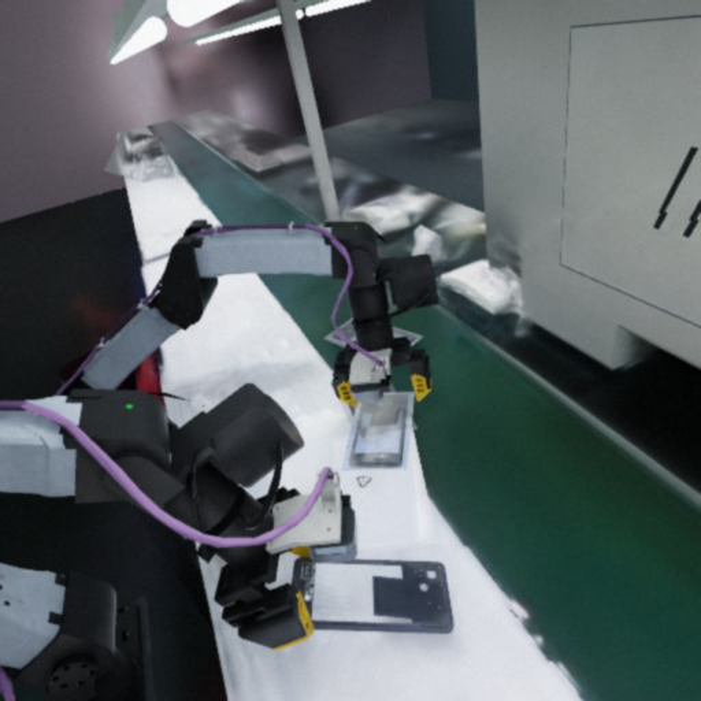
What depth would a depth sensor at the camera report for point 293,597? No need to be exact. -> ~44 centimeters
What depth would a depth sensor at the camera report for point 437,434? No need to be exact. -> ~77 centimeters
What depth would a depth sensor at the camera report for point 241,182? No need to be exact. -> ~234 centimeters
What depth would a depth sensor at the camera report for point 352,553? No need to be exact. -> ~44 centimeters
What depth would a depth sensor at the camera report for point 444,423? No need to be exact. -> ~79 centimeters
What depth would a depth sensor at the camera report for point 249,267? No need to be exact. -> ~69 centimeters
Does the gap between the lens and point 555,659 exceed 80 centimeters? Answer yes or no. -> no
